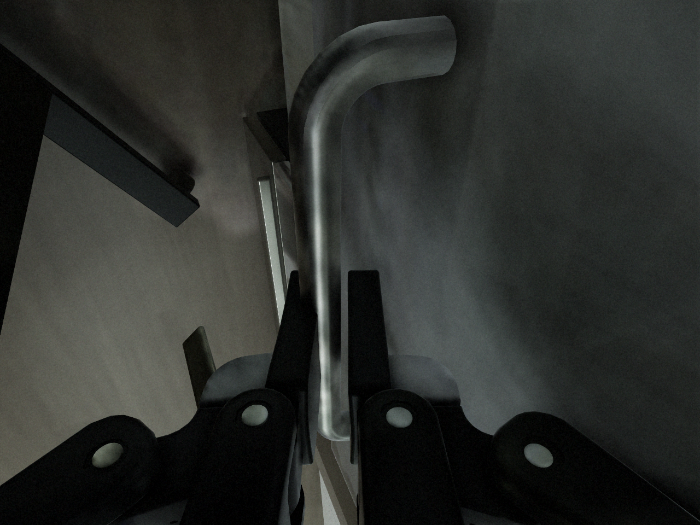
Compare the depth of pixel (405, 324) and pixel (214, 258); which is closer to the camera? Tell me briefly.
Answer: Pixel (405, 324) is closer to the camera.
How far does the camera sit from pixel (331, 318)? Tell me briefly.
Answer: It's about 9.1 cm away.
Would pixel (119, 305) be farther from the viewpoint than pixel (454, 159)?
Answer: Yes.
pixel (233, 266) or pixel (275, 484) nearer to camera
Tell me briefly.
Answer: Pixel (275, 484) is the nearer one.
